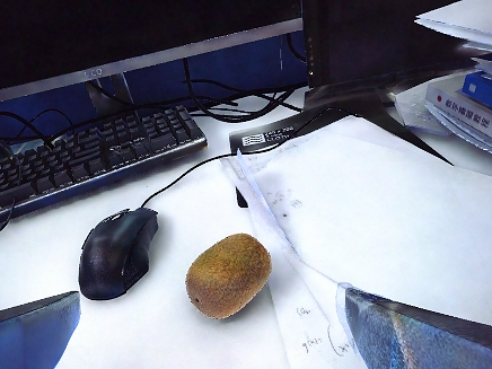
How far sideways must you move the gripper to be aligned with the black keyboard at <169, 135> in millimetres?
=> left 72mm
Compute the displacement from the fingertips to the spot at pixel <340, 152> in the end-effector frame. Use millimetres.
=> right 152mm, up 55mm, forward 312mm
Question for the scene: gripper goes 600mm ahead in its facing direction — is the spot at pixel <19, 203> still beyond it? Answer yes or no.
=> no
in gripper frame, up/down to the black keyboard at <169, 135> in millimetres?
=> up 79mm
What is the current distance between the fingertips and the brown kiwi at <207, 286> in millimetres?
=> 116mm
Quick check: fingertips to the black keyboard at <169, 135>, along the approach axis, how far in millimetres?
=> 363mm
Distance from the jaw tips to the black mouse at <129, 240> along the approach axis in millimetres?
=> 193mm
